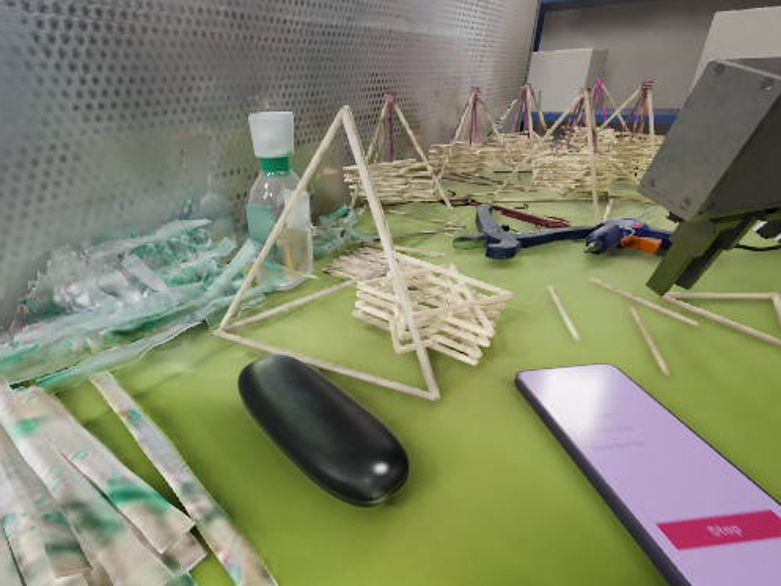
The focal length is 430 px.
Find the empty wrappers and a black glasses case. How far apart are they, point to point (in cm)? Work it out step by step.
Empty wrappers: at (74, 308), depth ~ 34.9 cm
Black glasses case: at (297, 421), depth ~ 23.2 cm
Gap in the image plane ~ 20.0 cm
Depth gap = 34.9 - 23.2 = 11.7 cm
Distance = sqrt(gap in the image plane**2 + depth gap**2) = sqrt(20.0**2 + 11.7**2) = 23.2 cm
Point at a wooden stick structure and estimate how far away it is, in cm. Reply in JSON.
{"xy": [593, 176], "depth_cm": 56.2}
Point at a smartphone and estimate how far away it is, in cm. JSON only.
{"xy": [692, 500], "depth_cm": 20.0}
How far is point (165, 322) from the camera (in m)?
0.349
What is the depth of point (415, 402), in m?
0.283
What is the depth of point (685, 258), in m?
0.331
